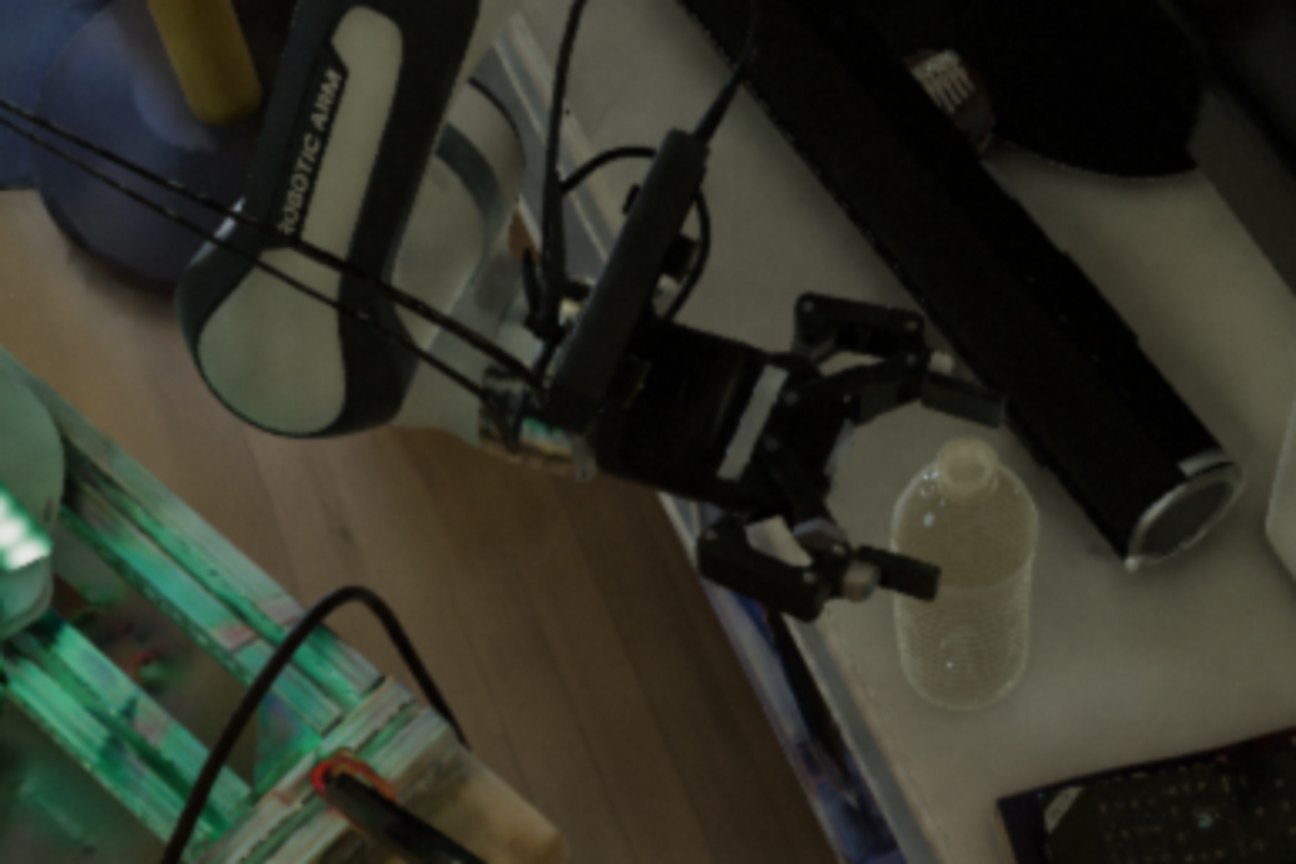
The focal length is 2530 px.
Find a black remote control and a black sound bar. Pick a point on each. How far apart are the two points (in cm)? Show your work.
Black remote control: at (1110, 828), depth ≈ 115.1 cm
Black sound bar: at (1160, 450), depth ≈ 121.0 cm
Difference across the image ≈ 18.1 cm
Depth difference = 121.0 − 115.1 = 5.9 cm
Distance = √(difference across the image² + depth difference²) = √(18.1² + 5.9²) = 19.0 cm
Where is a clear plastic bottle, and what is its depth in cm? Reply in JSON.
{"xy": [989, 611], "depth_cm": 113.5}
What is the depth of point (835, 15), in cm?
133.3
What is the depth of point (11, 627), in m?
1.07
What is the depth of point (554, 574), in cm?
201.1
